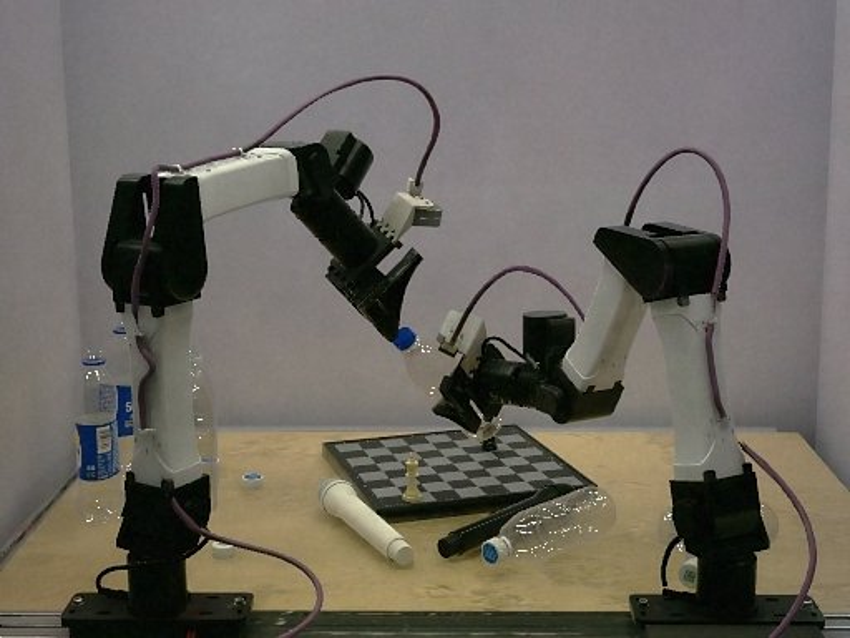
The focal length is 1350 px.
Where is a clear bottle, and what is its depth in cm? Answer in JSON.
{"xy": [100, 466], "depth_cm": 174.5}
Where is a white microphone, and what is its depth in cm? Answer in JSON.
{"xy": [399, 549], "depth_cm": 161.9}
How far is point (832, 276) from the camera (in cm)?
211.3
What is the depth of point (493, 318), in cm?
219.4
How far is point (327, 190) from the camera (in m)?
1.57
